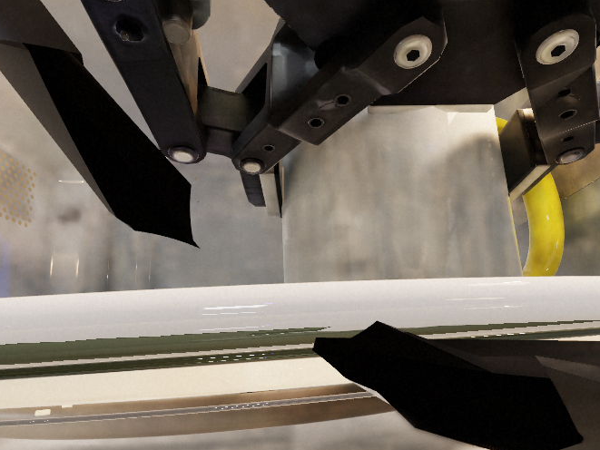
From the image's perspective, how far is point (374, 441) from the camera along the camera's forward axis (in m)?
0.06

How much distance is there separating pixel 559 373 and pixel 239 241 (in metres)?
0.31

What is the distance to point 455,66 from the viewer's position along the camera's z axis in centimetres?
8.3

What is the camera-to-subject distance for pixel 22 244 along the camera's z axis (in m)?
0.24

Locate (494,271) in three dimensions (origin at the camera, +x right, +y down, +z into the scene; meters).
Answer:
(0.053, 0.013, 0.102)

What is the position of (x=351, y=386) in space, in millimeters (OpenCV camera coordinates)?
(10, 30, 68)

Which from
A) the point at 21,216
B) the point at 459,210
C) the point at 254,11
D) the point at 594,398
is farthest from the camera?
the point at 21,216

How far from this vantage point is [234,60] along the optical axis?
243 millimetres

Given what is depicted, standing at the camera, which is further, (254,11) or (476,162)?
(254,11)

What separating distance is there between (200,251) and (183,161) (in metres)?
0.21

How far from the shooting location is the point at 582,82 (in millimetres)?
78

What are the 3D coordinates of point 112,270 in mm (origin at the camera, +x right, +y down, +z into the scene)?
(-146, 37, 302)

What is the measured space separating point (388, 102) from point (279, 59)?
31mm

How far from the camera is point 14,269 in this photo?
0.23 metres

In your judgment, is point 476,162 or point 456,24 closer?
point 456,24

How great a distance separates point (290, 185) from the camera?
0.428 feet

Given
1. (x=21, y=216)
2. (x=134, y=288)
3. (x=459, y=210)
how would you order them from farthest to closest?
(x=134, y=288), (x=21, y=216), (x=459, y=210)

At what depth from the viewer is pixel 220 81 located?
260 mm

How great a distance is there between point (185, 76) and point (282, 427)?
8.0 cm

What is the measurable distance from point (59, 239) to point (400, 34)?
0.28m

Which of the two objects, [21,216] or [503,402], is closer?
[503,402]

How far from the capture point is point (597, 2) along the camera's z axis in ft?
0.23
